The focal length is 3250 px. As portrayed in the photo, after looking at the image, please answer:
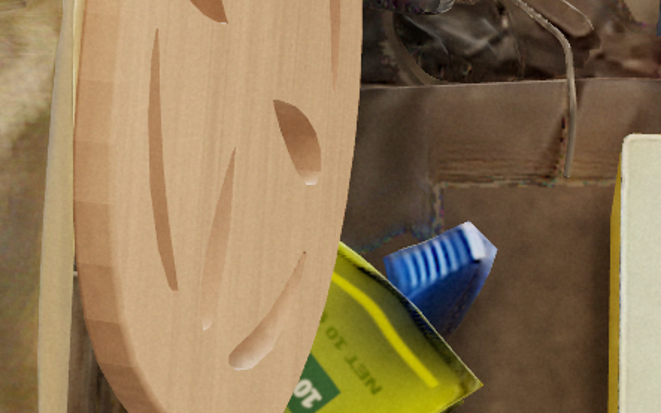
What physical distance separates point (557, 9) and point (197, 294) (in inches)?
16.40

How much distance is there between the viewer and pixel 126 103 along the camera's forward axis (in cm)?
55.3

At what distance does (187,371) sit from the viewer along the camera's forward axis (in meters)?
0.593

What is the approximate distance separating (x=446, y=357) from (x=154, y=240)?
13.02 inches

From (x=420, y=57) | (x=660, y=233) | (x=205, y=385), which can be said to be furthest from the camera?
(x=420, y=57)

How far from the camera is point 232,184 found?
24.19 inches

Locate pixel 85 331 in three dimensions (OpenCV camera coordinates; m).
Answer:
(-0.069, 0.035, 0.910)

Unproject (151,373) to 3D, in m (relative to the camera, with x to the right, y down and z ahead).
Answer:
(-0.032, 0.030, 0.574)

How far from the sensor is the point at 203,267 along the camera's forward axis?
0.600 meters

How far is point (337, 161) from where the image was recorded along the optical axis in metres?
0.681

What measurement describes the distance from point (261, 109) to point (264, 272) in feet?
0.107

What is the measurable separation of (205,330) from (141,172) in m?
0.050

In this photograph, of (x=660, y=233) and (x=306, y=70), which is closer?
(x=306, y=70)

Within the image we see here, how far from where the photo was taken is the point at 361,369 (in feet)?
2.953

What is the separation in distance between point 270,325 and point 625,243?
24.1 centimetres

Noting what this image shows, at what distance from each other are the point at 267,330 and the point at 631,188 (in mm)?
250

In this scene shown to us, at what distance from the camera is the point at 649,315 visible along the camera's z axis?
34.07 inches

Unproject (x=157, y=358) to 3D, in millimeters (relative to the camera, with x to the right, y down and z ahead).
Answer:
(-31, 27, 577)

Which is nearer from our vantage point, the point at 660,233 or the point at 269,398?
the point at 269,398

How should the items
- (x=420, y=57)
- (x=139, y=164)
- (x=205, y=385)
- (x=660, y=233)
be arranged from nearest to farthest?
(x=139, y=164) → (x=205, y=385) → (x=660, y=233) → (x=420, y=57)

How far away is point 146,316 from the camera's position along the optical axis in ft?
1.871

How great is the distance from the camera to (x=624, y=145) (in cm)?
88.4
